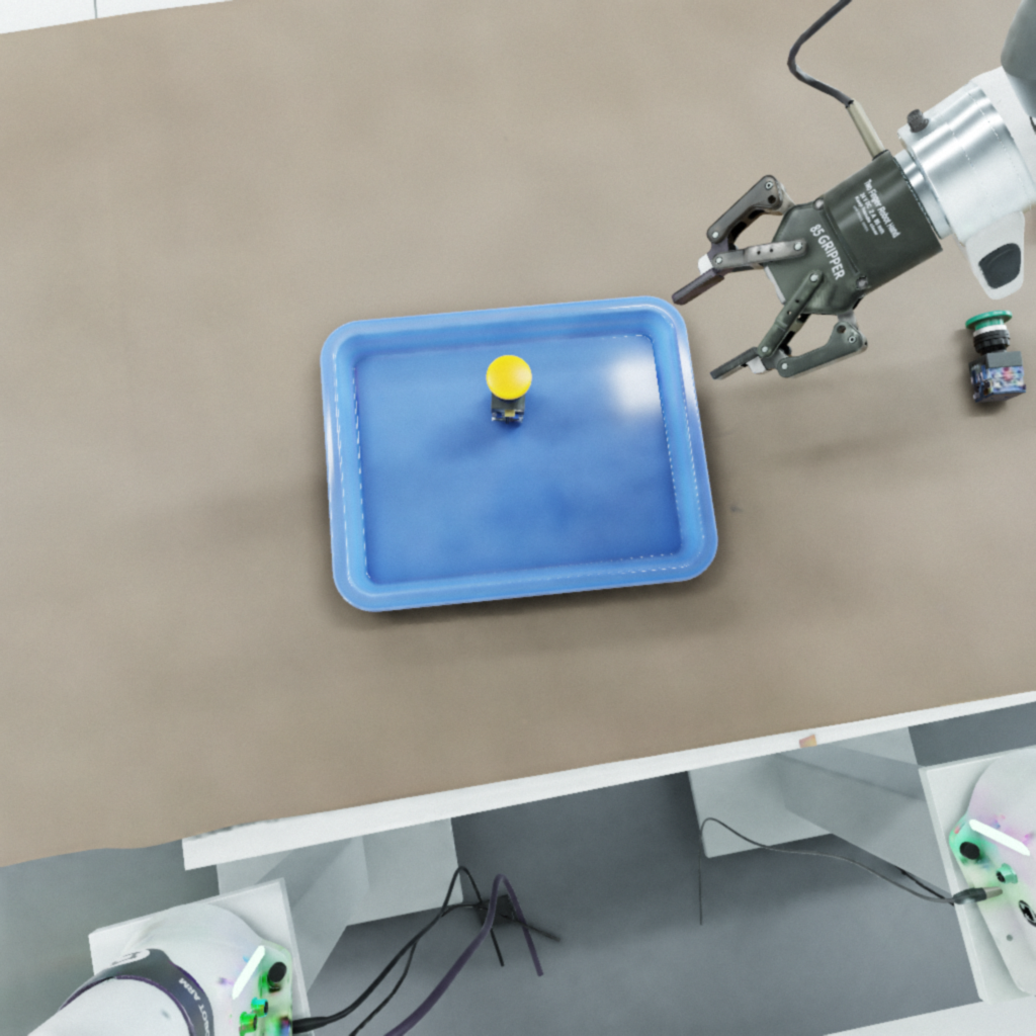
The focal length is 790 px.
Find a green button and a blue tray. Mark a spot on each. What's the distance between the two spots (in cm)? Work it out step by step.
Green button: at (1001, 374), depth ≈ 71.7 cm
Blue tray: at (566, 522), depth ≈ 71.1 cm
Offset in the image plane ≈ 41.8 cm
Depth offset = 71.7 - 71.1 = 0.6 cm
Total distance = sqrt(offset in the image plane^2 + depth offset^2) = sqrt(41.8^2 + 0.6^2) = 41.8 cm
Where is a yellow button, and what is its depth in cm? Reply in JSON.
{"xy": [505, 386], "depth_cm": 65.1}
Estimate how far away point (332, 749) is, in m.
0.67
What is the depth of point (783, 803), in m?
1.37
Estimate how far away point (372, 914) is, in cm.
132.5
